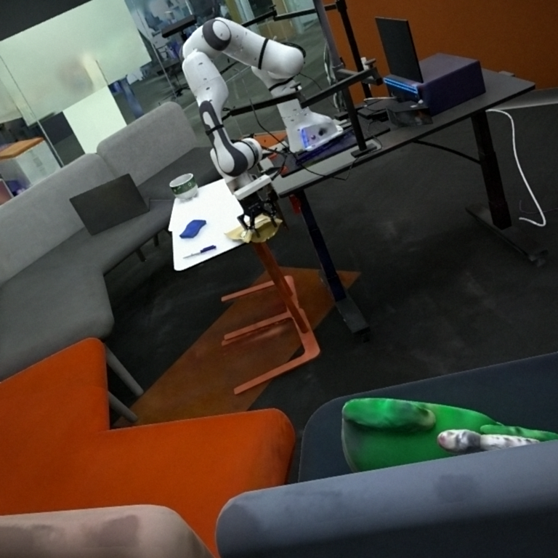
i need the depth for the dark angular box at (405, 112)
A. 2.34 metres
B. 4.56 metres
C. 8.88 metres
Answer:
A
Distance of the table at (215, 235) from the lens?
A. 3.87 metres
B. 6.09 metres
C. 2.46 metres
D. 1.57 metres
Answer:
C
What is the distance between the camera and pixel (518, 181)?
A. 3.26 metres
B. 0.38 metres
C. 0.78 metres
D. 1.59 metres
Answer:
A
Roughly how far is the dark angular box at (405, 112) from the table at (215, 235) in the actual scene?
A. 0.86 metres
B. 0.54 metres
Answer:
A
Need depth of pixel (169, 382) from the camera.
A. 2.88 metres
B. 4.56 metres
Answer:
A
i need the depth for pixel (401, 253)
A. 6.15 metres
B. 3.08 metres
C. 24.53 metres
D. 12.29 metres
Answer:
B
